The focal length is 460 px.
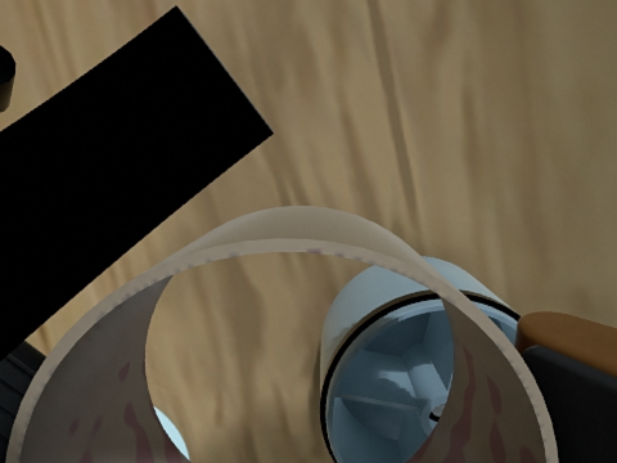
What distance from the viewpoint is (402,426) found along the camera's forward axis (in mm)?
170

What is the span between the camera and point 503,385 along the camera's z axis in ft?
0.252

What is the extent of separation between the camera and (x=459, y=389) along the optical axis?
0.350 ft

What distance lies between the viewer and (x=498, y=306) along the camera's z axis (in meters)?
0.130

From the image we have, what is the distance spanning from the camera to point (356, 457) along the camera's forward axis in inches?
5.86

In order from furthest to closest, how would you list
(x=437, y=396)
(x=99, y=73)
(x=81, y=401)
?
(x=437, y=396) > (x=81, y=401) > (x=99, y=73)

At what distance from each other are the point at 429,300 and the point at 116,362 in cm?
8.3

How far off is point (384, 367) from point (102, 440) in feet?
0.309

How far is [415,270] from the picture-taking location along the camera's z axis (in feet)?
0.198

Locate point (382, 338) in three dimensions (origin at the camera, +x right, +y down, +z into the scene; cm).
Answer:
(2.8, 4.0, 16.7)

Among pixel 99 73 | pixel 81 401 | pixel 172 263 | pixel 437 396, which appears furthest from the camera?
pixel 437 396

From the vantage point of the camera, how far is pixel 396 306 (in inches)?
5.18

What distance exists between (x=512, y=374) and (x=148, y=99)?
67 millimetres

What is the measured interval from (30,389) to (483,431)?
0.264 feet

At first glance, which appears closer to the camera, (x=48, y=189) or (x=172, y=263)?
(x=48, y=189)

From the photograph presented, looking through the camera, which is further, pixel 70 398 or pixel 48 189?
pixel 70 398

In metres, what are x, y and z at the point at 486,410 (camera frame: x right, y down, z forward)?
(0.036, 0.037, 0.089)

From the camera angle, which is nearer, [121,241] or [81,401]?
[121,241]

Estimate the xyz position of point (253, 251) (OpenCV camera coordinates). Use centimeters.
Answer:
(-0.7, 0.3, 6.0)

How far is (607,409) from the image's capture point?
6.6 cm

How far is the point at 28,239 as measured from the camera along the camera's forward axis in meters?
0.020
